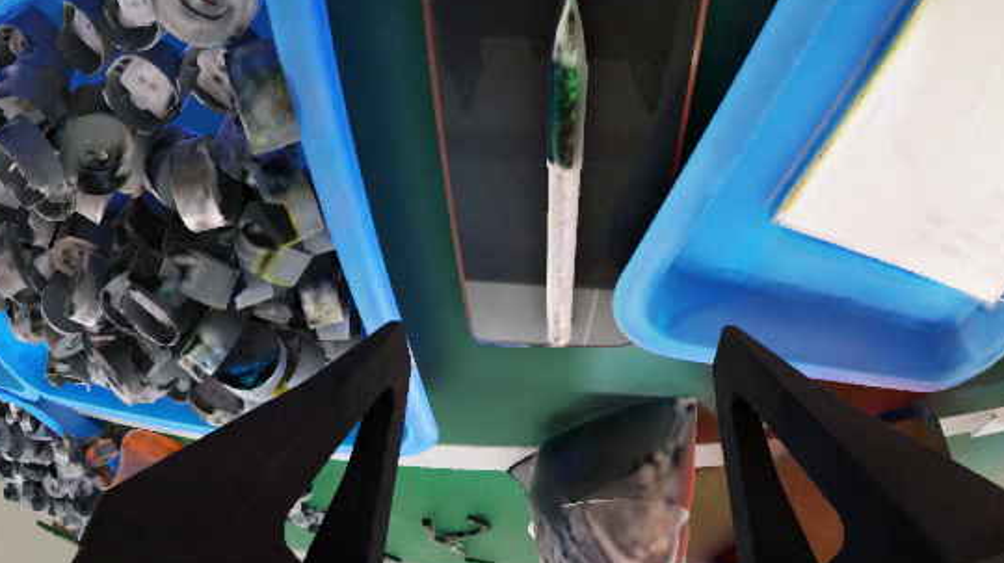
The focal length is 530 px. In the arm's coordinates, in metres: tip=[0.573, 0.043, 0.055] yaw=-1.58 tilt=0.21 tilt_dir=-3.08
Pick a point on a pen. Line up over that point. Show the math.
Pen: pixel (564, 58)
Going straight down, the gripper lands at: (560, 208)
Error right in the image ~ 0.000 m
Error up in the image ~ 0.046 m
Image right, in the arm's axes = (cos(yaw), sin(yaw)) = (cos(-1.58), sin(-1.58)) = (-0.009, -1.000)
Image up, in the arm's axes = (-sin(yaw), cos(yaw)) = (1.000, -0.009)
Move = error right * image right + error up * image up = 0.000 * (-0.009, -1.000) + 0.046 * (1.000, -0.009) = (0.046, 0.000) m
Target = tip + move = (0.573, 0.043) + (0.046, 0.000) = (0.619, 0.043) m
Length of the move = sqrt(0.046**2 + 0.000**2) = 0.046 m
Lined up to begin with (within 0.02 m)? 0.046 >= 0.02, so no
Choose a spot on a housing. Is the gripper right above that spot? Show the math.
Housing: pixel (112, 359)
Going straight down, the gripper lands at: (560, 208)
Error right in the image ~ -0.166 m
Error up in the image ~ -0.034 m
Image right, in the arm's axes = (cos(yaw), sin(yaw)) = (cos(-1.58), sin(-1.58)) = (-0.009, -1.000)
Image up, in the arm's axes = (-sin(yaw), cos(yaw)) = (1.000, -0.009)
Move = error right * image right + error up * image up = -0.166 * (-0.009, -1.000) + (-0.034) * (1.000, -0.009) = (-0.033, 0.166) m
Target = tip + move = (0.573, 0.043) + (-0.033, 0.166) = (0.540, 0.209) m
Length of the move = sqrt((-0.033)**2 + 0.166**2) = 0.169 m
Lined up (within 0.02 m)? 0.169 >= 0.02, so no
